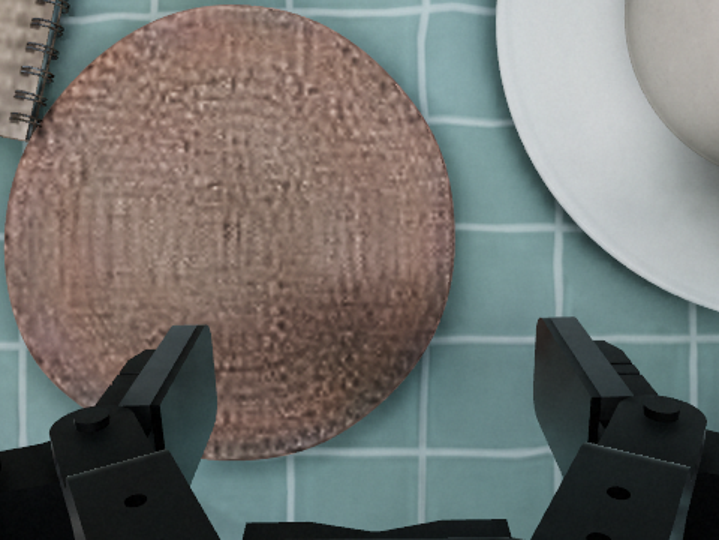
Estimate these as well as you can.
| line length the point at 541,386 to the brown woven round coaster seen at 267,227 (centimeters) | 13 |
| sensor-to-point at 207,153 distance (centimeters) | 26 |
| nearer of the point at 393,446 and the point at 541,386 | point at 541,386 |
| the brown woven round coaster seen at 267,227 range from camera (centimeters) | 26 |
| measured distance the point at 256,348 to the point at 355,77 (centimeters) | 10 |
| the point at 207,153 ↔ the point at 11,51 distance (centimeters) | 8 |
| the point at 11,51 depth from viewpoint (centimeters) | 26 |
| the point at 355,77 depth (from camera) (centimeters) | 26 |
